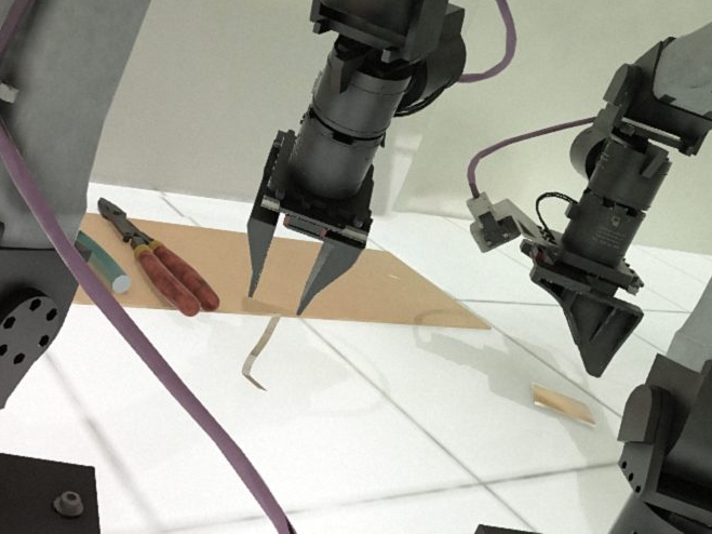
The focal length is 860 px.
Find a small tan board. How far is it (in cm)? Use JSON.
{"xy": [574, 409], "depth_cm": 84.3}
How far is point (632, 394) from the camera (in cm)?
54.5
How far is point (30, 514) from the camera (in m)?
0.42
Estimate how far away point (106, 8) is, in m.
0.35
